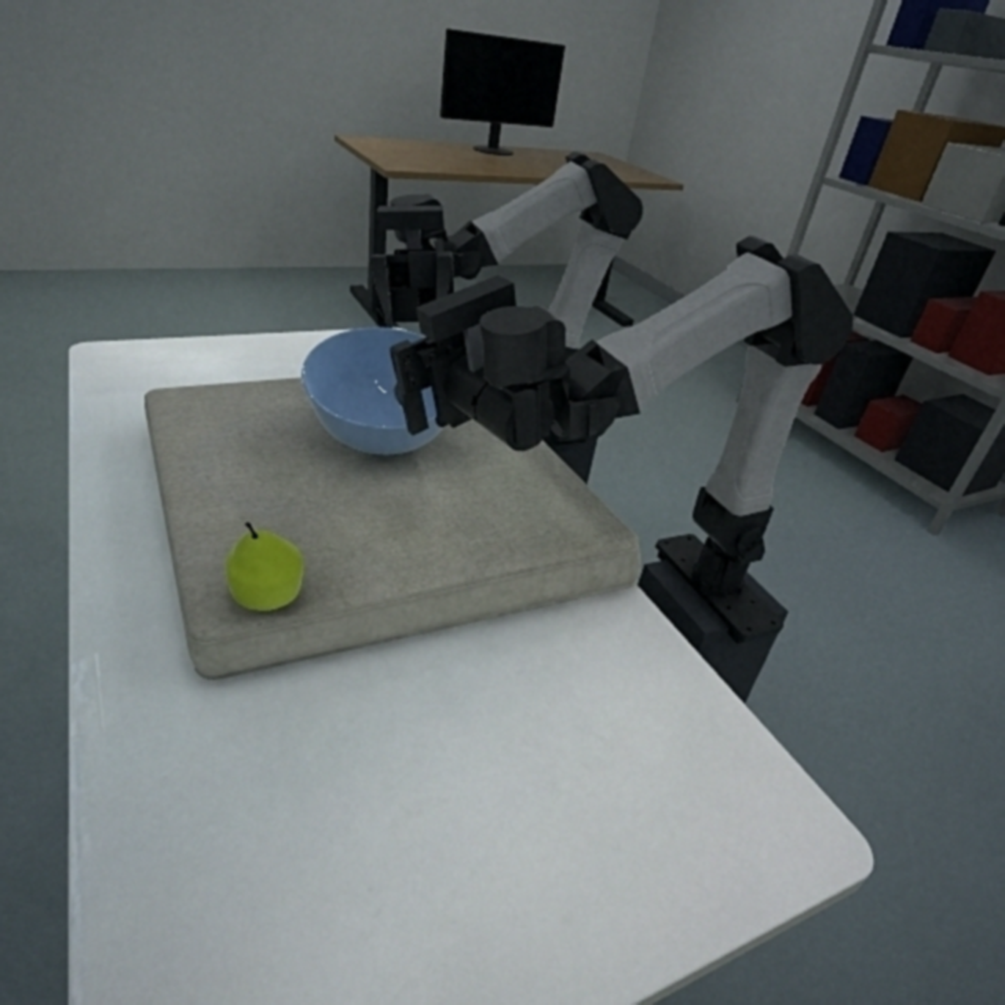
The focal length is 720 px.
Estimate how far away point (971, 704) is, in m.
1.83
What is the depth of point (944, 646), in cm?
201.1
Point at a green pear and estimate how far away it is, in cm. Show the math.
Location: (255, 569)
Opposite edges: (227, 554), (299, 590)
Size in pixels = sqrt((299 - 227)^2 + (590 - 554)^2) = 80 px
True size ≈ 7.1 cm
Distance from the camera = focal length * true size / size in pixels = 720 * 7.1 / 80 = 63.9 cm
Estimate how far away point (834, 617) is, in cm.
205.1
